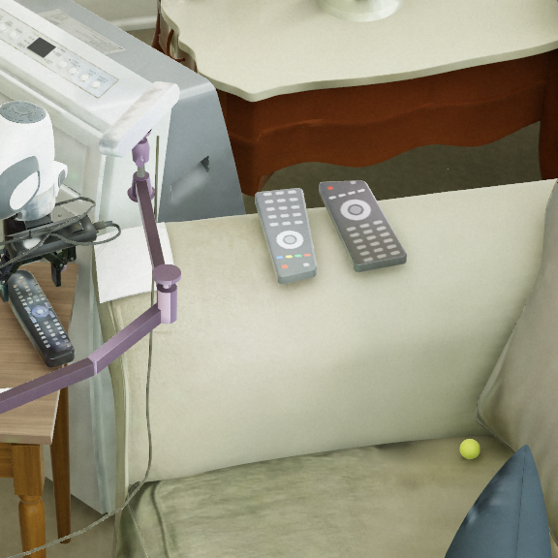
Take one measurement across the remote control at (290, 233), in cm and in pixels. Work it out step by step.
Real size: about 7.0 cm
Endpoints: (265, 239), (310, 230)
Size in the image = sqrt((310 - 265)^2 + (239 - 230)^2) = 46 px
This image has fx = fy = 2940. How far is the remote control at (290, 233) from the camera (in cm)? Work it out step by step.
Depth = focal length * real size / size in the image = 2940 * 7.0 / 46 = 447.4 cm
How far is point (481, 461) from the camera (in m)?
4.475
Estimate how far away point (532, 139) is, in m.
5.758
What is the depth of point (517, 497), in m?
3.938
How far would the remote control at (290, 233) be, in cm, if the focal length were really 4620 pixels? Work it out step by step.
Depth = focal length * real size / size in the image = 4620 * 7.0 / 46 = 703.0 cm
